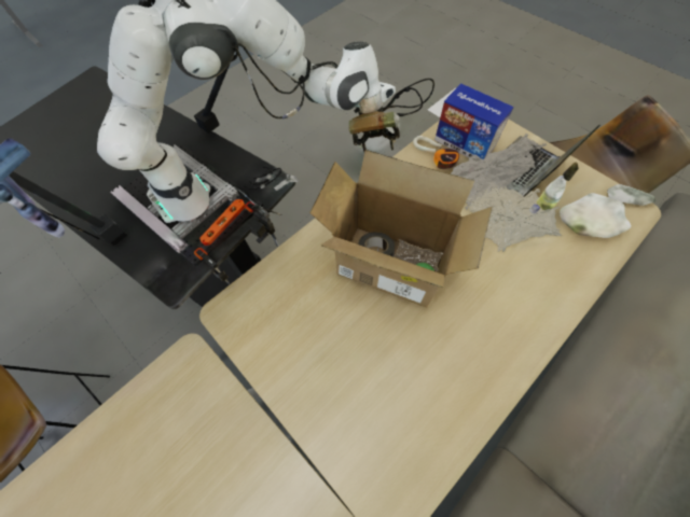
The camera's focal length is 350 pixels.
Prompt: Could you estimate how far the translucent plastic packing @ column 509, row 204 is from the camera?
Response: 1.3 meters

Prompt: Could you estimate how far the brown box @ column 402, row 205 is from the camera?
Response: 1.1 meters

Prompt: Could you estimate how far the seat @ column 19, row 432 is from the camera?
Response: 1.3 meters

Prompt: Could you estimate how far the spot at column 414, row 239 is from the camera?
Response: 1.2 meters

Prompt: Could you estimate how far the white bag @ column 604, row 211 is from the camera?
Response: 1.3 meters

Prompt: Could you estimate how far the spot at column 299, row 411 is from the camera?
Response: 1.0 meters

